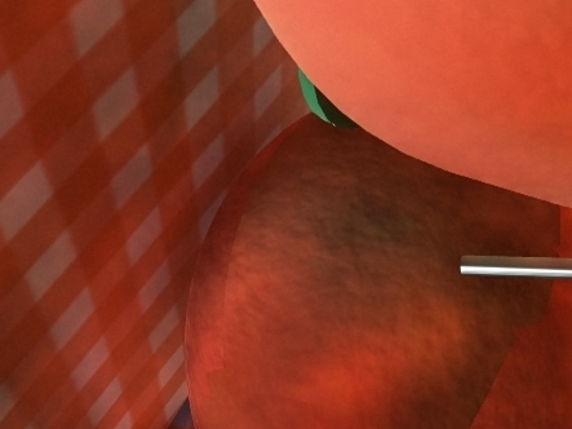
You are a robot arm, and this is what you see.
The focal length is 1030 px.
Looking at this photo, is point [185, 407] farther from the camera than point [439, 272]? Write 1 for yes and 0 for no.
1
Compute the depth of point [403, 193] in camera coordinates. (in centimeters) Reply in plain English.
The depth is 9.2 centimeters.
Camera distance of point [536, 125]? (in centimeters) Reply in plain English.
It's 4.5 centimeters away.
